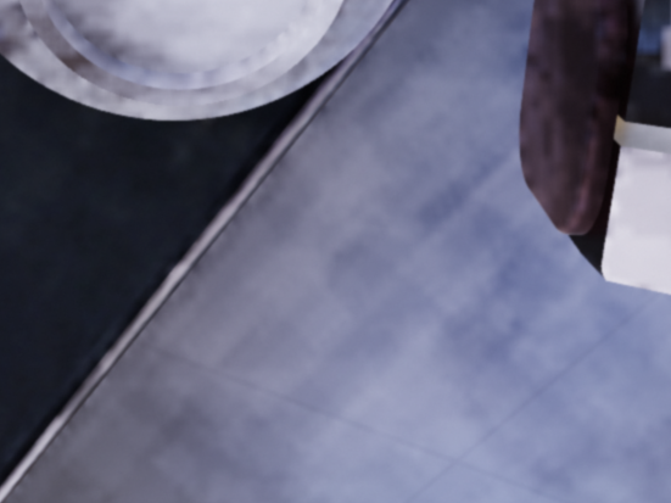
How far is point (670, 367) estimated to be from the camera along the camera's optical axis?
1594mm

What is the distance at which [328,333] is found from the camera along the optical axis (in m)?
1.45

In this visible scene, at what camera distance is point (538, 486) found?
1.75 m

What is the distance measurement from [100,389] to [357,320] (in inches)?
13.98

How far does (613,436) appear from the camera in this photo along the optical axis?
5.538ft

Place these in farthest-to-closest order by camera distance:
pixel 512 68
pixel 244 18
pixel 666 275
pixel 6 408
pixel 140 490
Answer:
pixel 140 490
pixel 512 68
pixel 6 408
pixel 244 18
pixel 666 275

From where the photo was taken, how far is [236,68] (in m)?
0.17

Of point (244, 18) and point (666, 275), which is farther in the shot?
point (244, 18)

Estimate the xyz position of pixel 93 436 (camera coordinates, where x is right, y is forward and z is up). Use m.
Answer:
(-0.339, 1.526, -0.259)

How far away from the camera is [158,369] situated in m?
1.45

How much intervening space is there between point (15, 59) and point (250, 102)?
3.9 cm

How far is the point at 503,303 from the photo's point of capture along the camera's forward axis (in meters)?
1.46

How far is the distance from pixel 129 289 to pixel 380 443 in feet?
4.51

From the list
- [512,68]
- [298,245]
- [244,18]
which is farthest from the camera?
[298,245]

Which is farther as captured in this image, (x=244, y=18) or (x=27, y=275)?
(x=27, y=275)

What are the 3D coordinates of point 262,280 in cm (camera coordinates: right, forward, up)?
(-9.0, 137.0, -3.6)

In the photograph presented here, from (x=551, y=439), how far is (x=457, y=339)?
0.29 metres

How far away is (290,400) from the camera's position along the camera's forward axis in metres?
1.53

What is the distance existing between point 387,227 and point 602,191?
121.7 cm

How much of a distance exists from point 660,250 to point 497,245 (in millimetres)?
1276

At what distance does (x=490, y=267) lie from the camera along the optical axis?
1411 millimetres

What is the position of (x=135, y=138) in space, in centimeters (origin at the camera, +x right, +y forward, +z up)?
(-4.6, 25.2, 2.6)

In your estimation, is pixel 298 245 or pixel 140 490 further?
pixel 140 490
